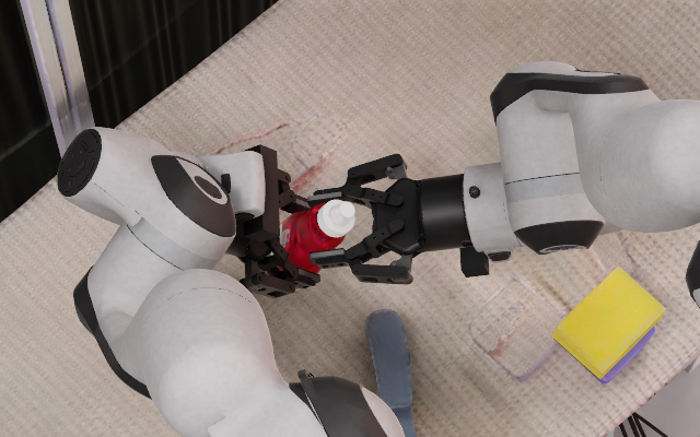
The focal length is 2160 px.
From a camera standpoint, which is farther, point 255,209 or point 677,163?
point 255,209

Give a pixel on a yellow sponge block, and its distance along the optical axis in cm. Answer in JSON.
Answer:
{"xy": [623, 319], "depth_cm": 226.1}

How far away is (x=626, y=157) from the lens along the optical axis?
5.825 feet

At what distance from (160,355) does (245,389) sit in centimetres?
7.7

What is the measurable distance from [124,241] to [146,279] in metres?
0.042

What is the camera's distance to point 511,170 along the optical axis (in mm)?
2065

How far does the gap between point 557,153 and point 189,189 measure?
350 mm

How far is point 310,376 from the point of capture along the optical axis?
1707 mm

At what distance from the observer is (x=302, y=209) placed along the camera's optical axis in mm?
2272

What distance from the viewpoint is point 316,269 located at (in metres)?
2.253

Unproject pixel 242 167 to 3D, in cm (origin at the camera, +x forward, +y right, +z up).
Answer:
(209.9, -10.5, 5.0)

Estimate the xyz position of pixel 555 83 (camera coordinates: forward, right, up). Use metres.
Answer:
(1.974, 0.188, 0.124)

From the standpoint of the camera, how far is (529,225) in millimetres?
2051

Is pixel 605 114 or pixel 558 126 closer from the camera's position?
pixel 605 114

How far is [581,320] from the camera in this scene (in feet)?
7.411

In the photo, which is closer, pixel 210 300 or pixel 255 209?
pixel 210 300

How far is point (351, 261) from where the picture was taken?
2.203 metres

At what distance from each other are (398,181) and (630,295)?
278 millimetres
